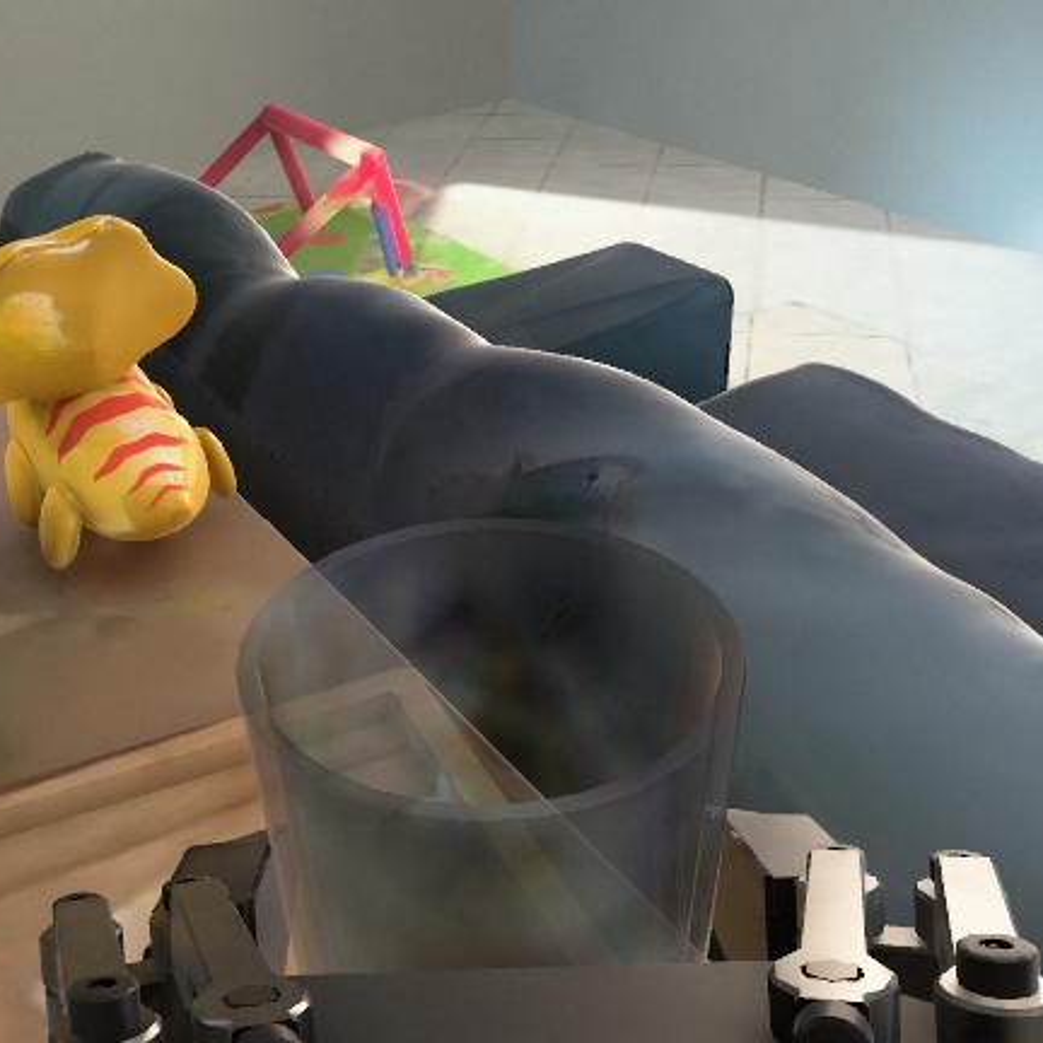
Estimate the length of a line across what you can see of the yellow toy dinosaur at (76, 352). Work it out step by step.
Actual span ≈ 12.3 cm
Endpoints: (38, 236), (139, 540)
Apparent span = √((139 − 38)² + (540 − 236)²) = 320 px
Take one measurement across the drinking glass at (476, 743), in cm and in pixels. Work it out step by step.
Actual span ≈ 6.2 cm
Endpoints: (251, 750), (738, 735)
Apparent span = √((738 − 251)² + (750 − 735)²) = 487 px
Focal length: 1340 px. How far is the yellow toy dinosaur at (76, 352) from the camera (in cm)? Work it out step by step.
Depth = focal length × actual span / apparent span = 1340 × 12.3 / 320 = 51.5 cm
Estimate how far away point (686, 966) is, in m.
0.138
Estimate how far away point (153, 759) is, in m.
0.418
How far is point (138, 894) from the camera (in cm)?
38.1
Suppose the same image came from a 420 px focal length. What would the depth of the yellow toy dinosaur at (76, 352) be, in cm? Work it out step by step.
Depth = focal length × actual span / apparent span = 420 × 12.3 / 320 = 16.1 cm
